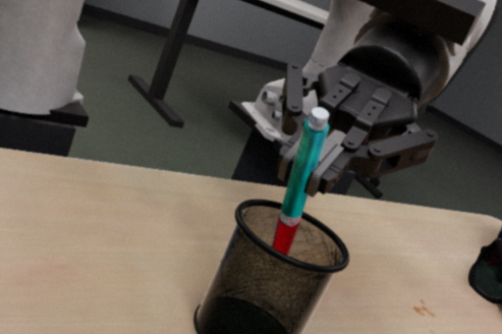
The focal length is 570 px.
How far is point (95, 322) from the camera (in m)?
0.392
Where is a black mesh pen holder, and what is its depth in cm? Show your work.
Pixel: (257, 329)
Edges: (217, 268), (316, 308)
Size in the image = sqrt((316 - 217)**2 + (308 - 268)**2) = 107 px
Actual size ~ 7.7 cm
Distance = focal length * actual size / size in the image = 570 * 7.7 / 107 = 41.0 cm
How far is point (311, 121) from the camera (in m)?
0.347
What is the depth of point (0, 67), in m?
0.615
